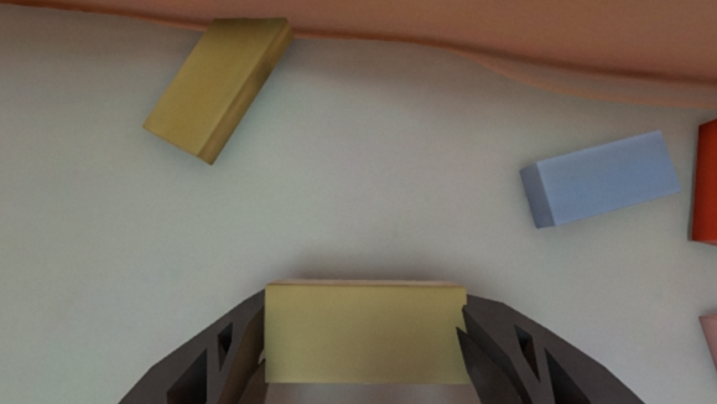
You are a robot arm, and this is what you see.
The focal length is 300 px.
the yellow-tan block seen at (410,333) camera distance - 3.3 in
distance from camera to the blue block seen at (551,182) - 5.0 in
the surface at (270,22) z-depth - 5.3 in
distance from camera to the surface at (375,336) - 3.3 in
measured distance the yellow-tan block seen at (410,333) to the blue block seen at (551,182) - 3.6 in
